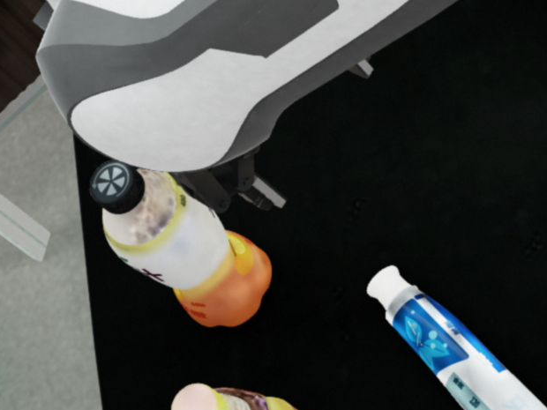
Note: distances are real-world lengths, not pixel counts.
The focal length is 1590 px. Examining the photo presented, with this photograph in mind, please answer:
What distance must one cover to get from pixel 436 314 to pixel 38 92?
101.9 centimetres

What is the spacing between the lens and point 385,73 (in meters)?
1.182

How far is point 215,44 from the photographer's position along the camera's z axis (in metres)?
0.577

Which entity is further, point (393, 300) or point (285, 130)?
point (285, 130)

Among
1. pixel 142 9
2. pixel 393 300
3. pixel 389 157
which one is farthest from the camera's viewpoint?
pixel 389 157

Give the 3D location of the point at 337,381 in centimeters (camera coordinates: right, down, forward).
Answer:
(4.4, 12.2, 109.9)

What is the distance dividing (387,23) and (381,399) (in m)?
0.568

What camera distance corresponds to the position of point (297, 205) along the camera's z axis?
3.825ft

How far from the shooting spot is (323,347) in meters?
1.113

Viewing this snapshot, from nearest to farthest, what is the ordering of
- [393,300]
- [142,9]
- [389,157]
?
[142,9], [393,300], [389,157]

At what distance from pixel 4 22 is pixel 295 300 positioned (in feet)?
2.802

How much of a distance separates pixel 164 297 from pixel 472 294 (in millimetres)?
235

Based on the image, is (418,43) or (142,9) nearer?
(142,9)

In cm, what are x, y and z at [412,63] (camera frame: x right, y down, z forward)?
(10.3, -10.5, 117.7)

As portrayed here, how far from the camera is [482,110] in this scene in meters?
1.140

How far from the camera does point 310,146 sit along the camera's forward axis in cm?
118.2

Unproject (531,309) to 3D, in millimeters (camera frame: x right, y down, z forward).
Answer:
(173, 70, 1067)

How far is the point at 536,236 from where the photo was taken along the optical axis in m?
1.086

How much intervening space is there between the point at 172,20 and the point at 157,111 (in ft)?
0.152

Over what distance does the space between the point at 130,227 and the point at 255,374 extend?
0.572ft

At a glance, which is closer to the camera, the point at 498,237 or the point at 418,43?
the point at 498,237

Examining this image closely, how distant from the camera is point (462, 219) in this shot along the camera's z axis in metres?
1.112

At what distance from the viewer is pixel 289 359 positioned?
1.119 m
